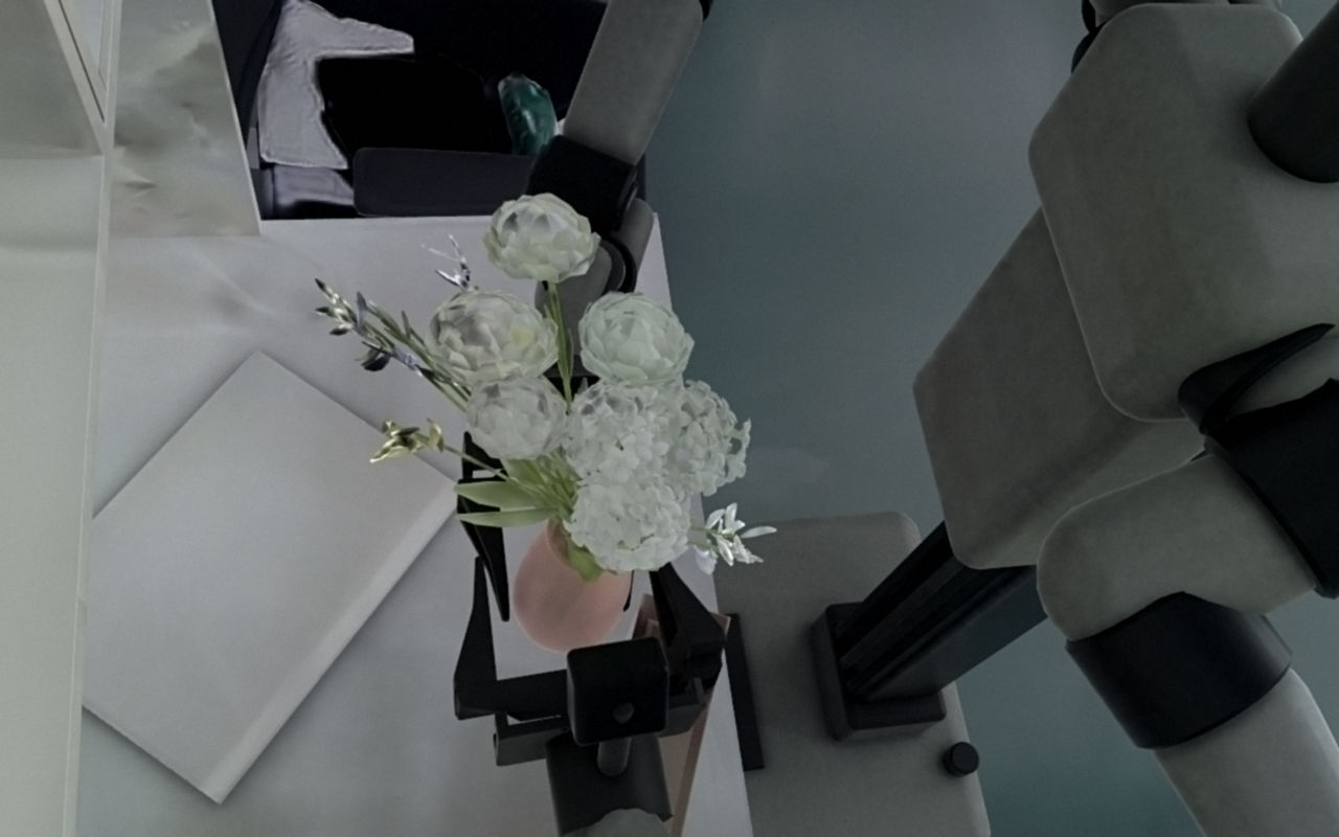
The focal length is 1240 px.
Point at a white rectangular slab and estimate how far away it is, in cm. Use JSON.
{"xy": [247, 595], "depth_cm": 95.5}
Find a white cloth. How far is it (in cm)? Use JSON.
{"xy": [291, 98], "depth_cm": 151.9}
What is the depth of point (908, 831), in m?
1.539
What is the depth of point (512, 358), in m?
0.491
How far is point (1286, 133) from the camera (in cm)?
58.0
